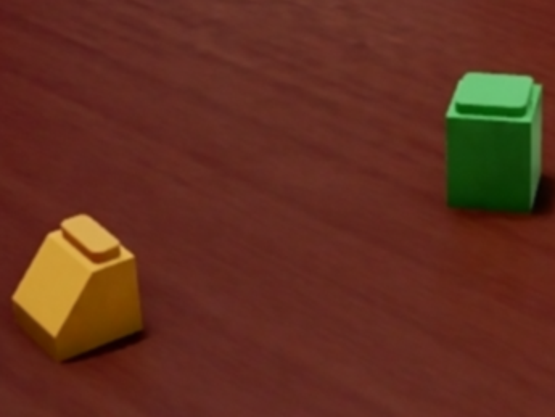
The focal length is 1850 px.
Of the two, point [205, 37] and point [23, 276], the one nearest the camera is point [23, 276].
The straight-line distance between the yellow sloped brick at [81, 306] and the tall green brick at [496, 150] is 17 cm.
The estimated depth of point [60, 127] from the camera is 77 cm.
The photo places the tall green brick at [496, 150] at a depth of 68 cm.
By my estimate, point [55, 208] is 71 cm from the camera.
